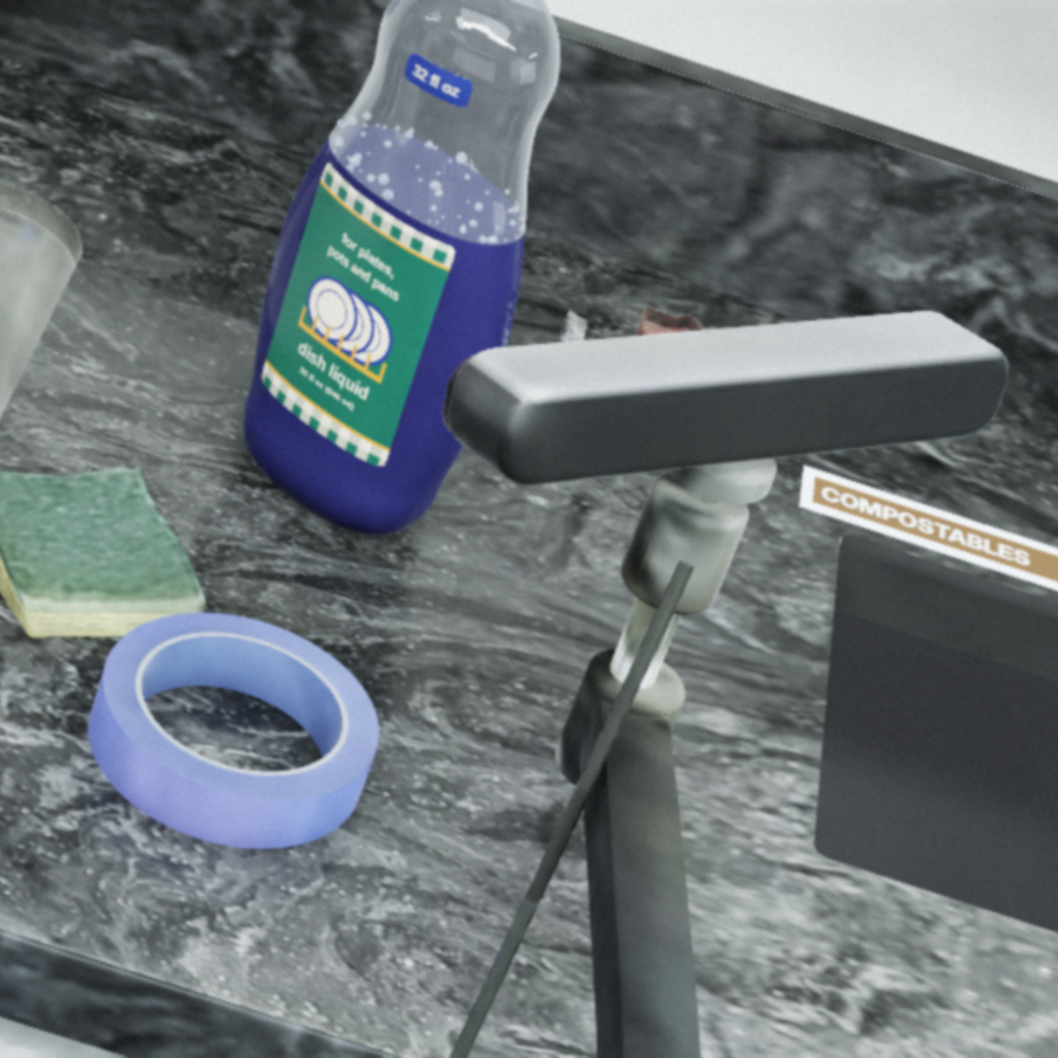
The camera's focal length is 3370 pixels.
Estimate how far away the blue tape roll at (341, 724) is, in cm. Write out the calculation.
Real size: about 10.3 cm
Opposite edges: (99, 686), (366, 775)
Size in pixels = sqrt((366 - 99)^2 + (775 - 686)^2) = 281 px
Distance = focal length * real size / size in pixels = 3370 * 10.3 / 281 = 123.5 cm
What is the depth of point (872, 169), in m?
1.607
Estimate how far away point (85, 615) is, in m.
1.291
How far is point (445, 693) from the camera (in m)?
1.329
